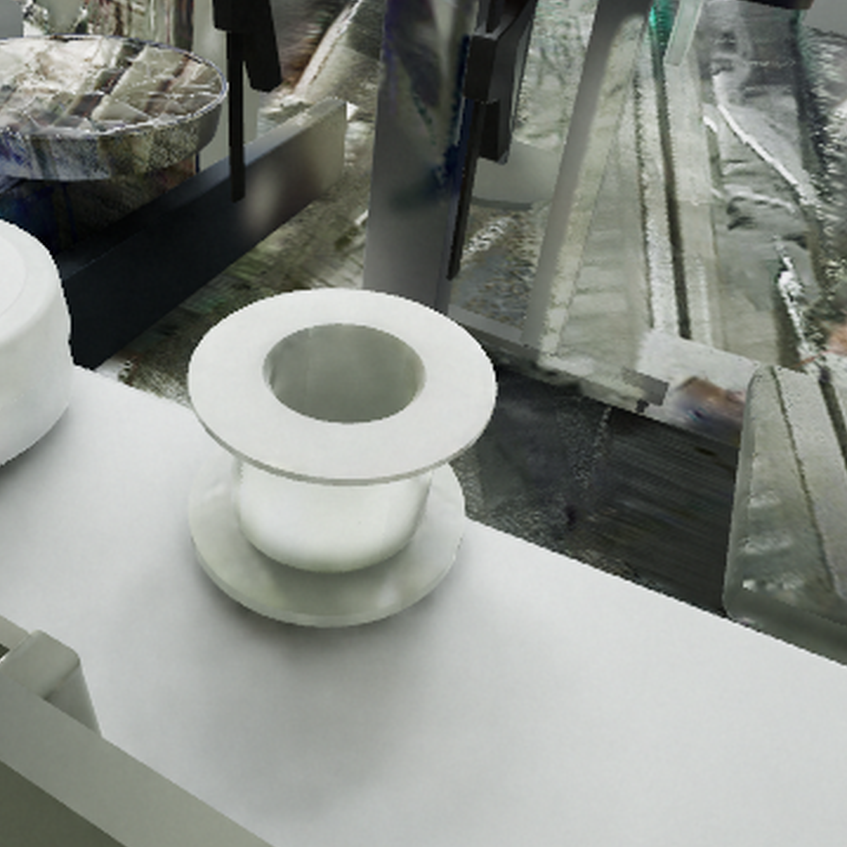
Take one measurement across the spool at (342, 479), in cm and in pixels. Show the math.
Actual span ≈ 6.3 cm
Opposite edges: (342, 287), (342, 626)
Apparent span = 626 - 287 = 339 px
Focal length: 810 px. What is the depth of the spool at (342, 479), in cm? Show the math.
Depth = focal length * actual span / apparent span = 810 * 6.3 / 339 = 15.1 cm
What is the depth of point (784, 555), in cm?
89.0
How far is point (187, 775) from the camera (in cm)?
11.6
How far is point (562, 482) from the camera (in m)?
1.648
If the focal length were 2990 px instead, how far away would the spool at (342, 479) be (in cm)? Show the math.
Depth = focal length * actual span / apparent span = 2990 * 6.3 / 339 = 55.6 cm
